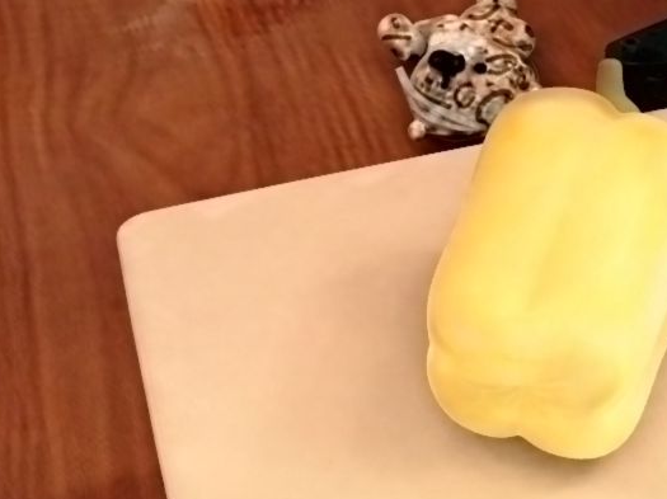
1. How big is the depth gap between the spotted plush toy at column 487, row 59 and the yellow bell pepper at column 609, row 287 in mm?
about 252 millimeters
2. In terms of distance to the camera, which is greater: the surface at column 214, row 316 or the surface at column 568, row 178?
the surface at column 214, row 316
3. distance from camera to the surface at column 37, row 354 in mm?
about 436 millimeters
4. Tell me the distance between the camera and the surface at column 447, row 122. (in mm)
about 486 millimeters
